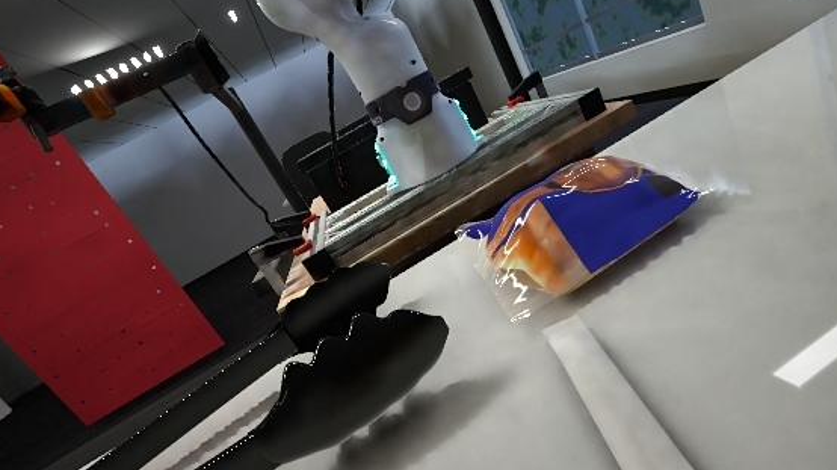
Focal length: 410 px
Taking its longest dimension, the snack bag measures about 104 millimeters.
